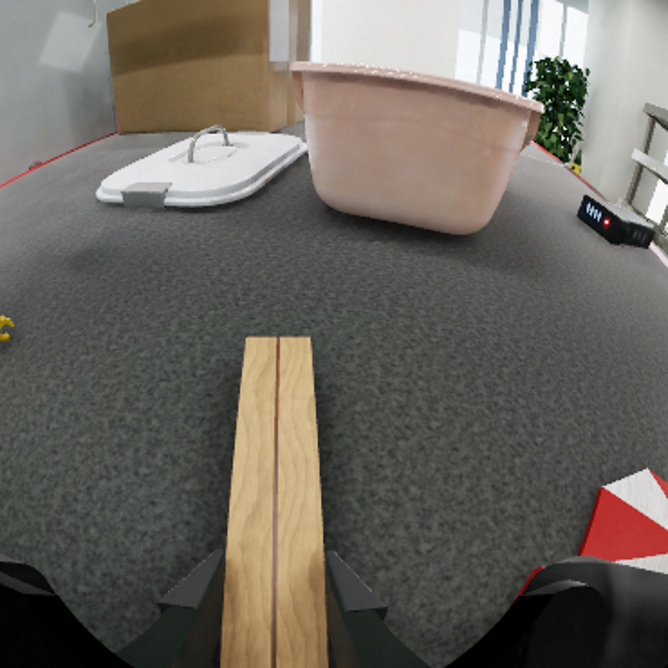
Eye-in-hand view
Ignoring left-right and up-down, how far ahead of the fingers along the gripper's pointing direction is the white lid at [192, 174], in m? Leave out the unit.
0.326
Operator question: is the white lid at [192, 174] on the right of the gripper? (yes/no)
No.
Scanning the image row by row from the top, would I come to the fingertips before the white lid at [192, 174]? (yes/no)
No.
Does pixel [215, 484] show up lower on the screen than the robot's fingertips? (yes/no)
No.
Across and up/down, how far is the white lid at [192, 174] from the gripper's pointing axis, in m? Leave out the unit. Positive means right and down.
[-0.107, -0.182]
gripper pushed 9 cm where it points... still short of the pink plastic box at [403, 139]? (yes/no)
Yes.
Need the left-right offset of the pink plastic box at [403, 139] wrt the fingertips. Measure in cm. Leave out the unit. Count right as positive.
9.5
